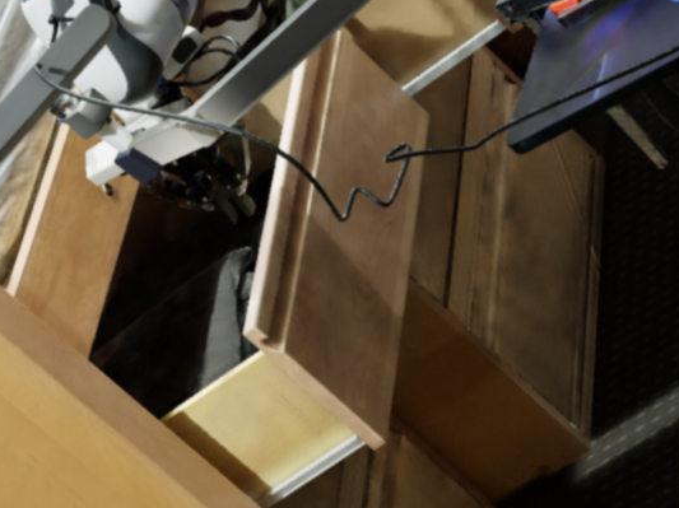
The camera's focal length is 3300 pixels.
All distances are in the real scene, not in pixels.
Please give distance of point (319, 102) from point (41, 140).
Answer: About 0.37 m.
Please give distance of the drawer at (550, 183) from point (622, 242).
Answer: About 0.13 m.
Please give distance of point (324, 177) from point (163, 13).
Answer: About 0.40 m.
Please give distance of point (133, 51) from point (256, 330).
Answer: About 0.32 m.
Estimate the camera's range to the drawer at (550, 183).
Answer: About 4.62 m.
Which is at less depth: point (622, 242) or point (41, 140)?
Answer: Point (41, 140).
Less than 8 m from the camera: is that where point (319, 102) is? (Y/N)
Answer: Y.
